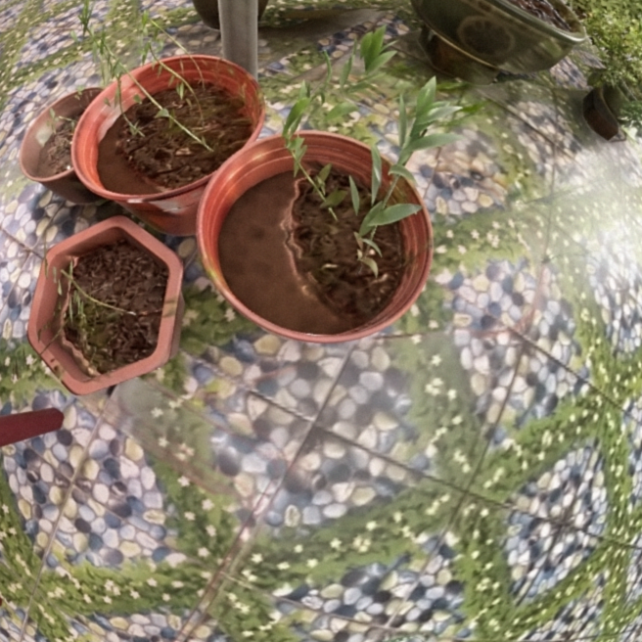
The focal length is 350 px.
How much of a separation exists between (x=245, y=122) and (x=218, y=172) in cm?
20.0

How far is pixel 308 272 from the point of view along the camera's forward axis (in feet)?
1.780

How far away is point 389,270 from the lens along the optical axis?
56.0 cm

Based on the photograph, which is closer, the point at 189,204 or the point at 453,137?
the point at 453,137

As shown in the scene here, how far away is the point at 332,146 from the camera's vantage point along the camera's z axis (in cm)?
52.7

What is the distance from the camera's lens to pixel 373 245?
14.81 inches

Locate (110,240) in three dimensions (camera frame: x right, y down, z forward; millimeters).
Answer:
(-370, -142, 524)

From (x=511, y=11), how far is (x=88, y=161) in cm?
114.6

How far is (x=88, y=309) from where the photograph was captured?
0.502 metres

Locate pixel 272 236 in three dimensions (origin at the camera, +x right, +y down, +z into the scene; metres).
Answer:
(-0.077, -0.136, 0.543)

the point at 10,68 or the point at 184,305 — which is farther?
the point at 10,68

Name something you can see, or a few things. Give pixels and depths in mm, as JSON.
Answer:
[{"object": "hexagonal terracotta plant pot", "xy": [125, 322], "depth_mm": 505}, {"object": "red round plant pot", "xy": [180, 132], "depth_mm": 550}]

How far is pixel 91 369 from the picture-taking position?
0.489 m

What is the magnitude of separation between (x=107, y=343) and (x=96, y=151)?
1.244 ft

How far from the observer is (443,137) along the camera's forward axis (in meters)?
0.231

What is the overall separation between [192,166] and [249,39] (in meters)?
0.403

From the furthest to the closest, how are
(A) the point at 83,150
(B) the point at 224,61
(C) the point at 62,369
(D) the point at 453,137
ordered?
(B) the point at 224,61
(A) the point at 83,150
(C) the point at 62,369
(D) the point at 453,137

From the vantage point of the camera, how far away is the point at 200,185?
46.9 cm
